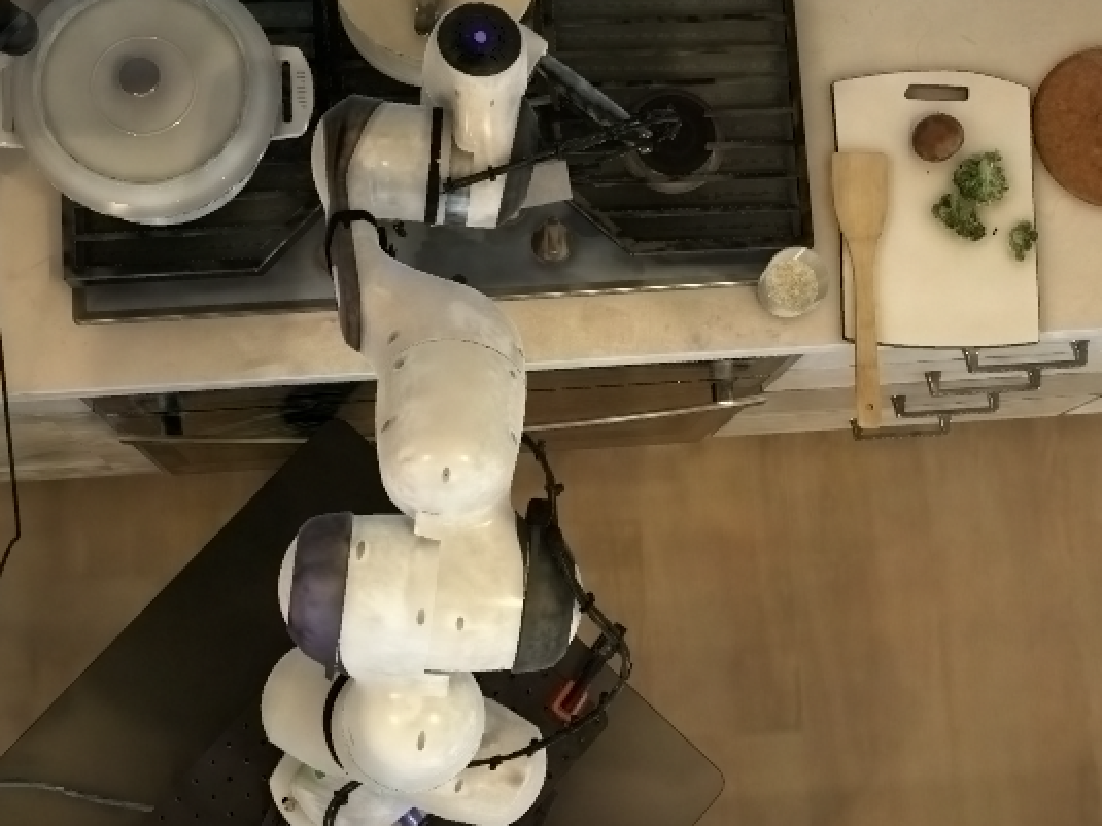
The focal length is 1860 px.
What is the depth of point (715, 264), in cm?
197.2
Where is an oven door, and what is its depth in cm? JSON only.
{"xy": [575, 406], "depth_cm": 229.3}
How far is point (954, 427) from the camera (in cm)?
294.4
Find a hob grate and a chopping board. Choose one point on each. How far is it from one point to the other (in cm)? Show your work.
Hob grate: at (674, 246), depth ≈ 192.4 cm
Chopping board: at (915, 254), depth ≈ 199.0 cm
Gap in the image plane ≈ 25.9 cm
Depth gap = 199.0 − 192.4 = 6.6 cm
Distance = √(gap in the image plane² + depth gap²) = √(25.9² + 6.6²) = 26.7 cm
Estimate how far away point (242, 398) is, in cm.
204.4
